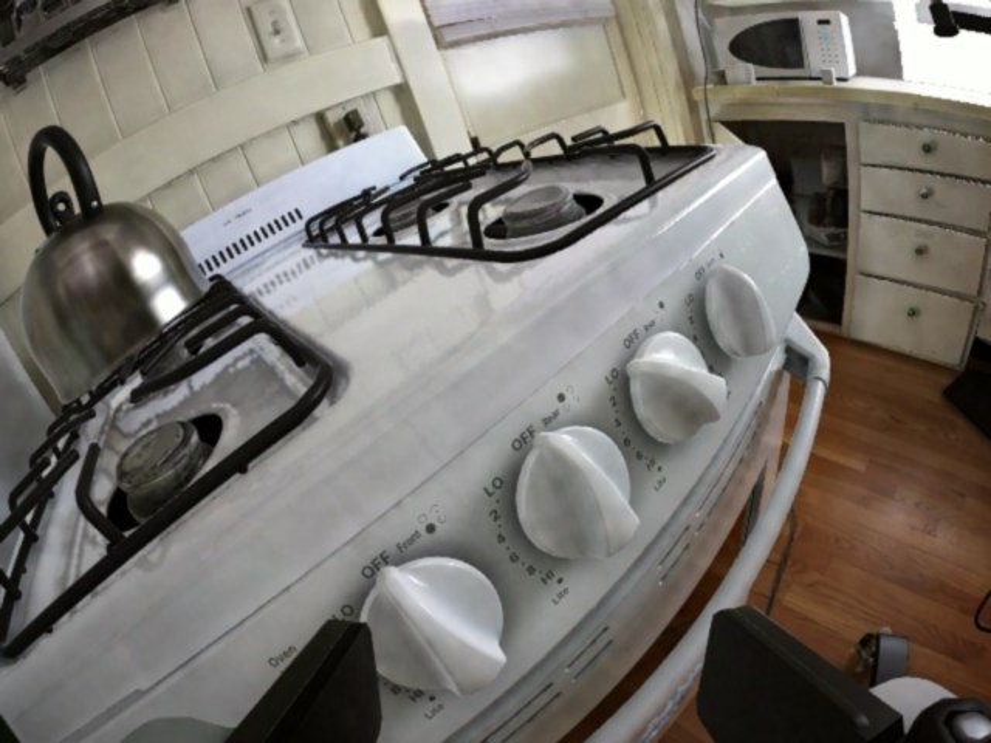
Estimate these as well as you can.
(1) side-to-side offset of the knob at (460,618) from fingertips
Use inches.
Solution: left by 0.7 inches
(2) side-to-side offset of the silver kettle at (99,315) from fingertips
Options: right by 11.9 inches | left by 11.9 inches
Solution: left by 11.9 inches
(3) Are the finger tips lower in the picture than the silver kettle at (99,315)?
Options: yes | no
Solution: yes
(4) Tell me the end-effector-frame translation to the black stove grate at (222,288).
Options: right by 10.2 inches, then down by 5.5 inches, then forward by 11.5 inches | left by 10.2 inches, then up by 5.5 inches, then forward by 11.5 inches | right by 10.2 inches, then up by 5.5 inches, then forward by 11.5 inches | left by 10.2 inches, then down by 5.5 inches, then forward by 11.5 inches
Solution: left by 10.2 inches, then up by 5.5 inches, then forward by 11.5 inches
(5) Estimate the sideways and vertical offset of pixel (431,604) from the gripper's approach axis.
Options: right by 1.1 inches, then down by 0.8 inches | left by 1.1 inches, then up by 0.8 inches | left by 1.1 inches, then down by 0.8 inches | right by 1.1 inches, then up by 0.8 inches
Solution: left by 1.1 inches, then down by 0.8 inches
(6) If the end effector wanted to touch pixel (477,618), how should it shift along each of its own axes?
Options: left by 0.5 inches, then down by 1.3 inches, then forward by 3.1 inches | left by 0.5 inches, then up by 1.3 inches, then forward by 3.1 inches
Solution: left by 0.5 inches, then down by 1.3 inches, then forward by 3.1 inches
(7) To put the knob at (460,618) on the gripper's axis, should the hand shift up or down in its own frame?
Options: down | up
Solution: down
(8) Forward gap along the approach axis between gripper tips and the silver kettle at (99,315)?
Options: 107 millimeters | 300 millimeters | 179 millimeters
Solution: 179 millimeters
